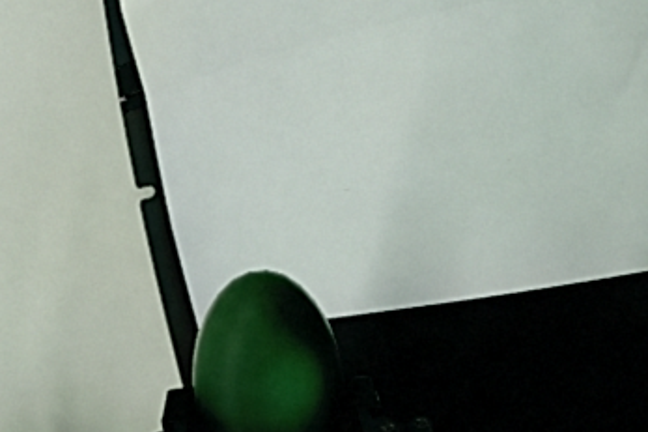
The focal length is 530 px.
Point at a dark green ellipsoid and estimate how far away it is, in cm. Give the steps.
Position in the image: (292, 374)
Edge pixels: (194, 390), (343, 377)
Apparent span = √((343 - 194)² + (390 - 377)²) = 150 px
Real span ≈ 4.7 cm
Distance from the camera = focal length · real span / apparent span = 530 · 4.7 / 150 = 16.6 cm
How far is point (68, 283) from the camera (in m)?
0.312
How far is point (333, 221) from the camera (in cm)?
23.8
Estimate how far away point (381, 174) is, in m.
0.226
